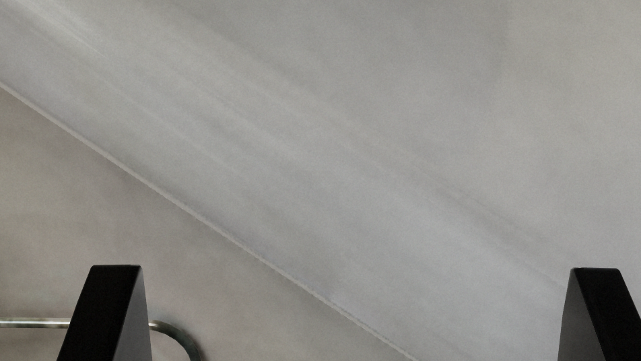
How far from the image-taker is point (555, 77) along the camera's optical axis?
31.2 cm

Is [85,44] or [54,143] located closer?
[85,44]

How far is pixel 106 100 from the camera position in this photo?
10.86 inches

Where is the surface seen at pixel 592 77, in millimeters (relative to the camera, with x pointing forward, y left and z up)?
(318, -84, 32)

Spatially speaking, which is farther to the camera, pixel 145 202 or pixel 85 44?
pixel 145 202

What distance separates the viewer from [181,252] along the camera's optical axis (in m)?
0.32

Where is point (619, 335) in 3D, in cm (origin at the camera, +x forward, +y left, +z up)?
(13.2, -3.8, -2.0)

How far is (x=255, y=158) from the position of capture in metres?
0.27

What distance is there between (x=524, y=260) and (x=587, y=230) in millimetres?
23

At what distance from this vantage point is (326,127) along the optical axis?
0.892 ft

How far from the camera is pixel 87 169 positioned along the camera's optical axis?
32.0cm

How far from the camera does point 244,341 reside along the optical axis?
1.098 feet

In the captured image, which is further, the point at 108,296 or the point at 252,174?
the point at 252,174

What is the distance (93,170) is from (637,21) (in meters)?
0.18

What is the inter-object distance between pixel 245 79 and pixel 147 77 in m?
0.03

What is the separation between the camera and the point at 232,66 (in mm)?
273

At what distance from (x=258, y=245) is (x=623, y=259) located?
98 mm
